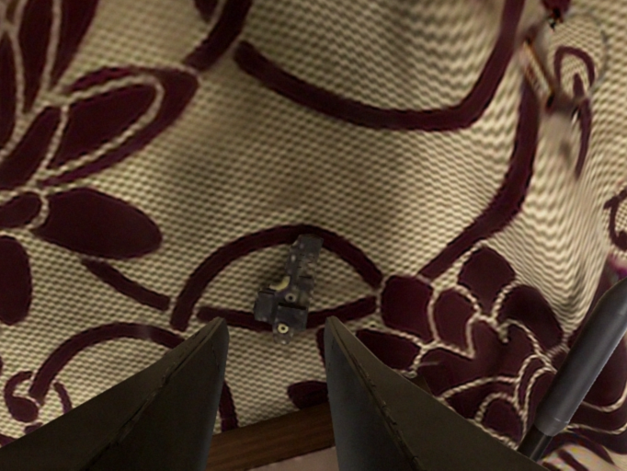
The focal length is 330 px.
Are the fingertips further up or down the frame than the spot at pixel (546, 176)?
The fingertips are further down in the frame.

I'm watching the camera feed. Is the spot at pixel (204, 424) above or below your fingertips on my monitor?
In the picture, the spot at pixel (204, 424) is below the fingertips.

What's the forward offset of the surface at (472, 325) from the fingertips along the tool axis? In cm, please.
1.4 centimetres.

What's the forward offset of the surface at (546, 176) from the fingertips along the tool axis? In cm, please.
2.0 centimetres.

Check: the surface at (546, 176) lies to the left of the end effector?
No.

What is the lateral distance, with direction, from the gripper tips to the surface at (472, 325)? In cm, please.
7.7 centimetres right, more or less.

